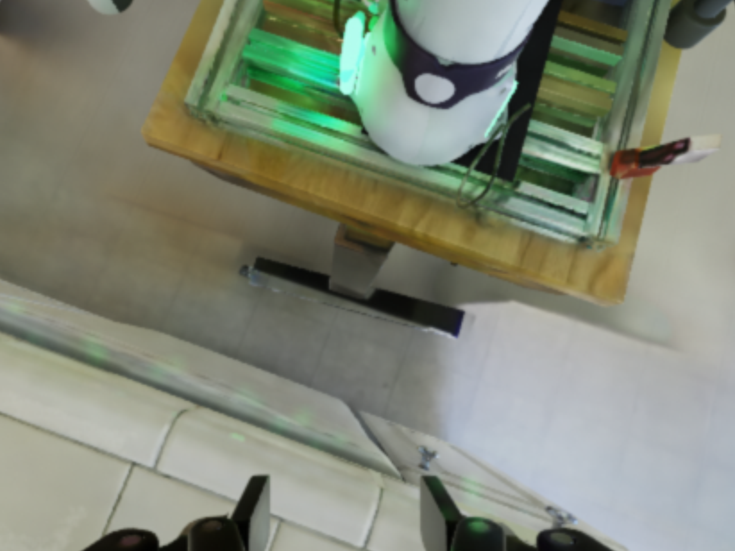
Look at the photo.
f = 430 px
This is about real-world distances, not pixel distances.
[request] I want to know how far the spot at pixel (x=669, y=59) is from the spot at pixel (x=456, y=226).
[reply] 36.4 cm
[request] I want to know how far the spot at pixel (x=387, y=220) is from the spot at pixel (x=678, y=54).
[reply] 44.3 cm
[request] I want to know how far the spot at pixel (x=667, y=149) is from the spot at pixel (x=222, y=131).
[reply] 46.0 cm
